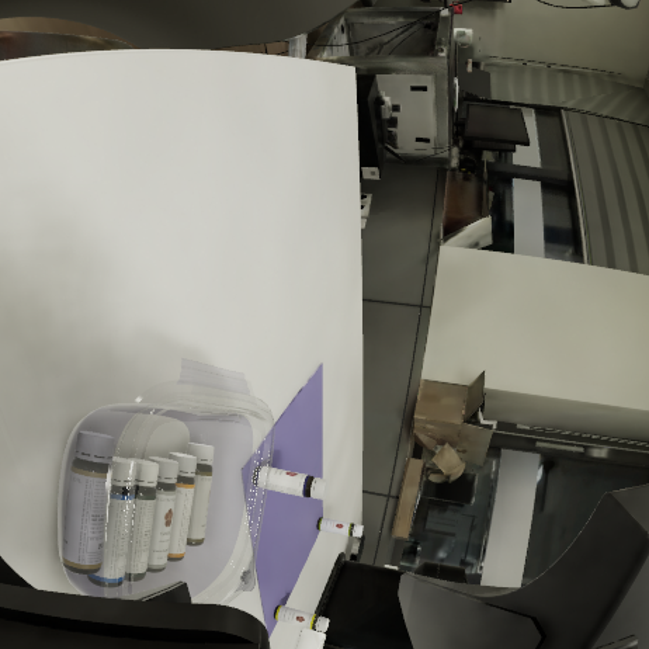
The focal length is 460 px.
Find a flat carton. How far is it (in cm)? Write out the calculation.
Location: (410, 493)
Edges: (400, 539), (417, 459)
Apparent size = sqrt((417 - 400)**2 + (539 - 459)**2) = 82 px
True size ~ 33.3 cm
Distance = focal length * true size / apparent size = 460 * 33.3 / 82 = 186.8 cm
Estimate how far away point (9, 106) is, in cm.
15.0
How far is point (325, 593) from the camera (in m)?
0.915
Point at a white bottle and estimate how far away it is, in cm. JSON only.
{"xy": [291, 479], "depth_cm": 46.5}
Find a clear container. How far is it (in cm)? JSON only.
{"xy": [212, 429], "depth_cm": 26.6}
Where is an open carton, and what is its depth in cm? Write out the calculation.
Location: (447, 412)
Edges: (448, 383), (462, 472)
Apparent size = sqrt((462 - 448)**2 + (472 - 383)**2) = 90 px
True size ~ 38.9 cm
Distance = focal length * true size / apparent size = 460 * 38.9 / 90 = 198.8 cm
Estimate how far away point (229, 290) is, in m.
0.385
